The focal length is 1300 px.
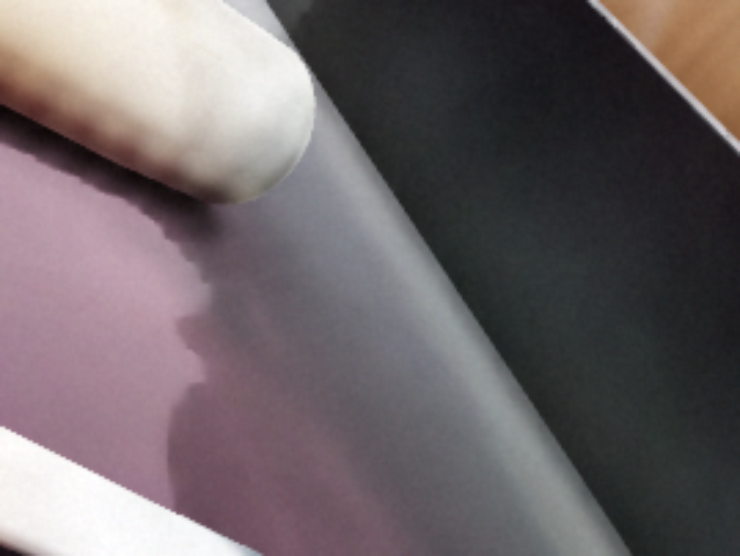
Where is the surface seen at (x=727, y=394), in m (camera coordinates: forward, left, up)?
(0.193, -0.052, -0.017)

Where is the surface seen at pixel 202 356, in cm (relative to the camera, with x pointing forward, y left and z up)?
(14.2, 1.9, -0.9)

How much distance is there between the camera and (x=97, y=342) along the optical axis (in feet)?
0.420

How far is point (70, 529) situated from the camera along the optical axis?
90 millimetres

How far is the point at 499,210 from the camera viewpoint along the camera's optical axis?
23.0cm

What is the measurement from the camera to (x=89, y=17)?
0.455ft

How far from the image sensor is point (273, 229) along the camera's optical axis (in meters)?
0.187

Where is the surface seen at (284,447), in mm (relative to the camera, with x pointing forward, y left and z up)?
(140, 9, -18)

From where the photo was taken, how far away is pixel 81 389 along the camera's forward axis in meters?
0.119

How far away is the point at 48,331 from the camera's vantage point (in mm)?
123

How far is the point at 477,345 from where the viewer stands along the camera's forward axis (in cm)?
21.6

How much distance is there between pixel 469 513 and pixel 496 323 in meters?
0.065

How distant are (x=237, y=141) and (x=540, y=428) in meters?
0.078

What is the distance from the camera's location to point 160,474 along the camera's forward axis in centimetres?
11.9
